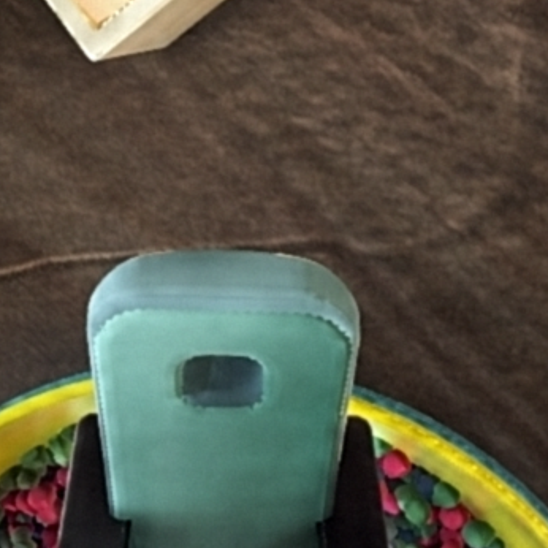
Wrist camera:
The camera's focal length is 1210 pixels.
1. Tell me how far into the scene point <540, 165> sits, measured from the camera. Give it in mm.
Roughly 282 millimetres from the viewpoint.
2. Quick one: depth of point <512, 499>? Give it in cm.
Close to 22.0 centimetres.
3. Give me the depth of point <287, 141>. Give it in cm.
28.8 centimetres.
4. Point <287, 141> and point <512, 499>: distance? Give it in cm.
About 10.7 centimetres.
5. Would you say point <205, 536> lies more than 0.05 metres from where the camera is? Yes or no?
Yes
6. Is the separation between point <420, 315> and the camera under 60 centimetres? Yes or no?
Yes
